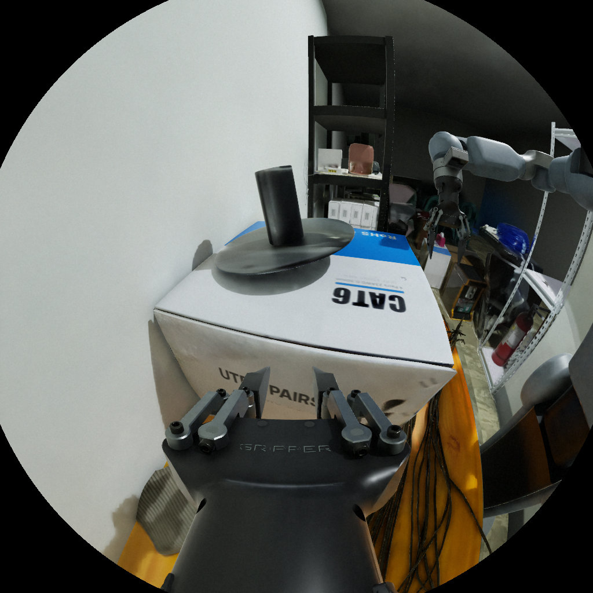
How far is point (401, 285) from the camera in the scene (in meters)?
0.293

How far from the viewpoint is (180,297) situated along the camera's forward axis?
27.1cm

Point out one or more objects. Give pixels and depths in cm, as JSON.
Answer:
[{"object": "pink container", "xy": [360, 151], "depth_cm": 93.9}, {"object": "red fire extinguisher", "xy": [504, 349], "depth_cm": 102.1}, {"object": "dark grey disc", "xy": [285, 246], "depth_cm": 32.4}]

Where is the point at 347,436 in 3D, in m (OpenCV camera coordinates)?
(0.018, 0.048, 0.065)

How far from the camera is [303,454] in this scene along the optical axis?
0.063 metres

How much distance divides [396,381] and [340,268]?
7.47 inches

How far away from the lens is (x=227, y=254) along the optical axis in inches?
13.84

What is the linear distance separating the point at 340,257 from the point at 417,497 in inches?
17.24

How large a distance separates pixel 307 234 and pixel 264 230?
0.365 feet

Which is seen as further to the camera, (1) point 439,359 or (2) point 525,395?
(2) point 525,395

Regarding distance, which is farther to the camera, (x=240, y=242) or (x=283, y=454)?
(x=240, y=242)

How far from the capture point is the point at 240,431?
76 millimetres

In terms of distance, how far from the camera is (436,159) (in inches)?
15.23

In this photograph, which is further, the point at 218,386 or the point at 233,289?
the point at 218,386

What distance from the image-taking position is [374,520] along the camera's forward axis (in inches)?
7.77

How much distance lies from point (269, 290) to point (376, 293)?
0.453ft

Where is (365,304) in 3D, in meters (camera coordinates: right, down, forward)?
(0.083, 0.009, 0.257)

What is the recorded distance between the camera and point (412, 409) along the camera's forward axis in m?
0.216
